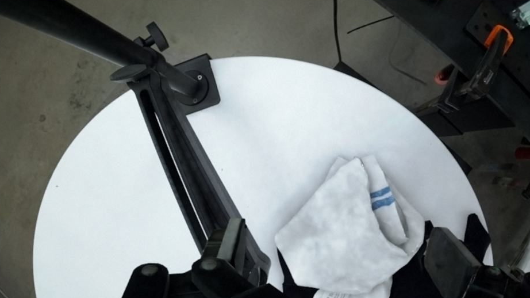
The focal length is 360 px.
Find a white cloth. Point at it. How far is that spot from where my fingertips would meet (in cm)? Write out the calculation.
Where the fingertips would meet: at (336, 230), depth ≈ 16.8 cm
White cloth: at (363, 219), depth ≈ 46.9 cm
Ahead = object depth − fingertip depth = 46.9 − 16.8 = 30.1 cm
Right of the fingertips ≈ 9.6 cm
Down from the fingertips ≈ 2.4 cm
Total distance = √(ahead² + right² + down²) = √(30.1² + 9.6² + 2.4²) = 31.7 cm
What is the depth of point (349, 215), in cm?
48.3
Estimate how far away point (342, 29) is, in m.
1.183
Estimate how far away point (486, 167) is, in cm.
104.2
